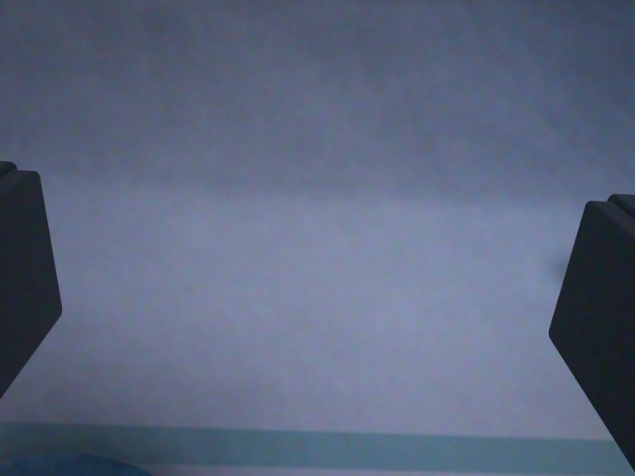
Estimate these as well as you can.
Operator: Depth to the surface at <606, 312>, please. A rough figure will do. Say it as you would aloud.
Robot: Seven centimetres.
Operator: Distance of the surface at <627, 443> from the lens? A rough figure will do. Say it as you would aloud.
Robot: Six centimetres.
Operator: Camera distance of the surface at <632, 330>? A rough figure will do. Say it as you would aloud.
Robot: Six centimetres.
